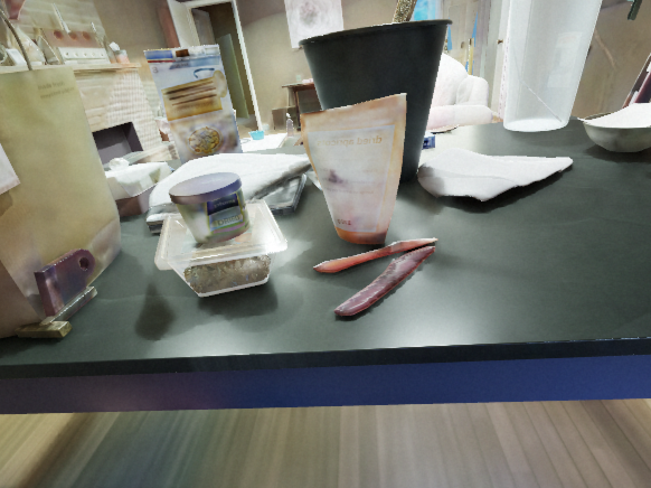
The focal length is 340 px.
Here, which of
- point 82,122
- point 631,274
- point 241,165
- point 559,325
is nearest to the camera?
point 559,325

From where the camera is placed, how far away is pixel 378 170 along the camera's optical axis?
445 millimetres

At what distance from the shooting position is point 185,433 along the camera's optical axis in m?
1.093

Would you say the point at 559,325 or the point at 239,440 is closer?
the point at 559,325

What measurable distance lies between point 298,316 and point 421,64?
471 millimetres

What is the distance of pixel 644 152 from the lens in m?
0.679

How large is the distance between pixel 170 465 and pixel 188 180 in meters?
0.984

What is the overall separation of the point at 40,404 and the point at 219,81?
2.744ft

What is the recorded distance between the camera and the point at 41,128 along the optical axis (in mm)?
414

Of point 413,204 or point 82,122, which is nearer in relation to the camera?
point 82,122

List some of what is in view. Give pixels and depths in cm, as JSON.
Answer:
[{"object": "tall frosted plastic bin", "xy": [540, 105], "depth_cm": 89.0}, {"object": "light gray cloth", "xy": [440, 176], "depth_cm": 65.7}, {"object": "tall cardboard package", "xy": [197, 108], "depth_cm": 93.5}, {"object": "upright snack packet", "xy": [352, 166], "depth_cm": 45.7}, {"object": "tub", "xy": [207, 215], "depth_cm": 39.9}]

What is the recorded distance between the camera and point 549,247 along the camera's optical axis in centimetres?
42.5

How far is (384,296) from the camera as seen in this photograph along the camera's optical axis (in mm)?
384

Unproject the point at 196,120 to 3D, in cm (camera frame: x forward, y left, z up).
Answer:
(94.3, 35.6, 33.9)

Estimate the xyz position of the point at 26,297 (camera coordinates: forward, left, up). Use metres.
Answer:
(0.388, 0.342, -0.061)

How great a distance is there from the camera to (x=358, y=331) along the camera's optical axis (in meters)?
0.338

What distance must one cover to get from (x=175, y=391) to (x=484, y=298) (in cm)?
37.0

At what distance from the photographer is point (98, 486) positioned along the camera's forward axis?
0.981 meters
